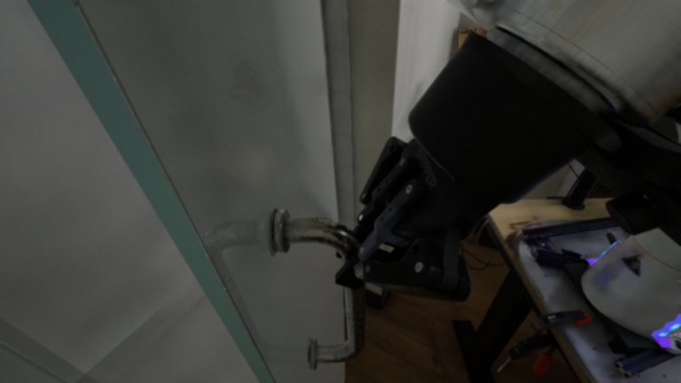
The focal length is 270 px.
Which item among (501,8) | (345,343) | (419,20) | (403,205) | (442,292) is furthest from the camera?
(419,20)

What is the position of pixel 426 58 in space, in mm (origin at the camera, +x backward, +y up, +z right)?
(-918, 450, 293)

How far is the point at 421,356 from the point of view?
3.891ft

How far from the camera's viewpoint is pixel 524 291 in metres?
0.62

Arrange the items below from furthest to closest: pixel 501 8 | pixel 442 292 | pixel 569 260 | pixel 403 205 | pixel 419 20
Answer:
1. pixel 419 20
2. pixel 569 260
3. pixel 403 205
4. pixel 442 292
5. pixel 501 8

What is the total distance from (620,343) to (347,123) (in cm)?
76.2

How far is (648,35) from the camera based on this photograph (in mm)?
78

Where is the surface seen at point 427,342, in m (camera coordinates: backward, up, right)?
(-1.232, -0.688, 0.398)

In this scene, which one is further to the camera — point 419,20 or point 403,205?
point 419,20

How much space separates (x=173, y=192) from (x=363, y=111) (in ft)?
2.53

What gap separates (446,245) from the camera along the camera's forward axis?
12.9 cm

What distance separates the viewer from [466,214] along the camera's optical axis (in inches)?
5.09

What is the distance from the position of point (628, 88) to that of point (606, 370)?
59.2 cm

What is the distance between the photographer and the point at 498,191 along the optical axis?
0.397ft

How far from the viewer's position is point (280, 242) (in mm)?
182

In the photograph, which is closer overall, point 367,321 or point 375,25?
point 375,25

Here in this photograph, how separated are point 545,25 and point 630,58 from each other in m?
0.03

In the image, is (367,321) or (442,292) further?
(367,321)

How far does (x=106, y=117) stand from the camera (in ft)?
0.22

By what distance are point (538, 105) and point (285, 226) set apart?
0.15 meters

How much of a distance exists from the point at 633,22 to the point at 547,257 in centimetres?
67.4

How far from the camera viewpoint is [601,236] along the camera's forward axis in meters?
0.67

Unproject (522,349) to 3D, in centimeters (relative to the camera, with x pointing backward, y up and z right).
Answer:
(-54.7, -32.0, 36.8)
